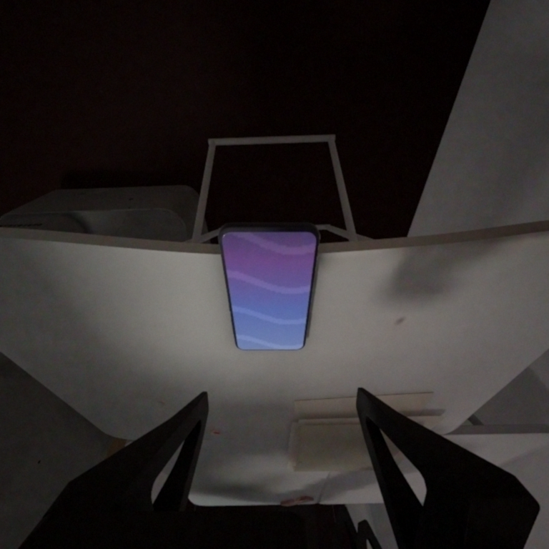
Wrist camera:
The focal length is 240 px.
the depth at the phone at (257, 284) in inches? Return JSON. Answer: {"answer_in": 7.4}
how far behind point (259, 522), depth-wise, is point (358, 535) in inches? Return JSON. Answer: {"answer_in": 9.1}
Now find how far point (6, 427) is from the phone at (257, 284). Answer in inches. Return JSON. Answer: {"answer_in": 19.3}
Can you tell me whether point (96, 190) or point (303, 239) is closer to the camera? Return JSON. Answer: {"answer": "point (303, 239)"}
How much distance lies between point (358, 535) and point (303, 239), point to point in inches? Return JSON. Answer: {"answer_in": 14.7}
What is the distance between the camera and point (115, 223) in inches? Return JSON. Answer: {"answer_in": 25.6}
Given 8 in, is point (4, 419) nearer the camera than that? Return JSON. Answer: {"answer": false}
